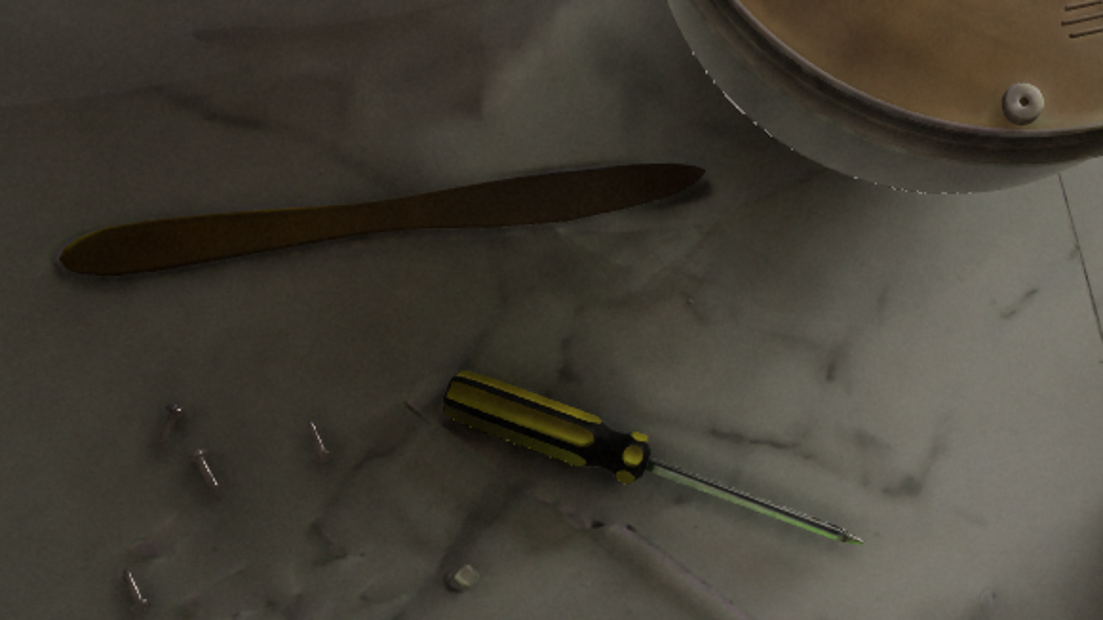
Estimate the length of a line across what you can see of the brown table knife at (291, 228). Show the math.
Real size ≈ 21.9 cm
Endpoints: (59, 257), (701, 178)
Size in the image = √((701 − 59)² + (257 − 178)²) = 647 px
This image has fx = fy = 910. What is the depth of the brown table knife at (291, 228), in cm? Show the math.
Depth = focal length × real size / size in the image = 910 × 21.9 / 647 = 30.8 cm
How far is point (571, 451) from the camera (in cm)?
29.3
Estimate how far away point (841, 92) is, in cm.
23.0
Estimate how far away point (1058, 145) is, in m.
0.233
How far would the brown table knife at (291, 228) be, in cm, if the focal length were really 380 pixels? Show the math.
Depth = focal length × real size / size in the image = 380 × 21.9 / 647 = 12.9 cm
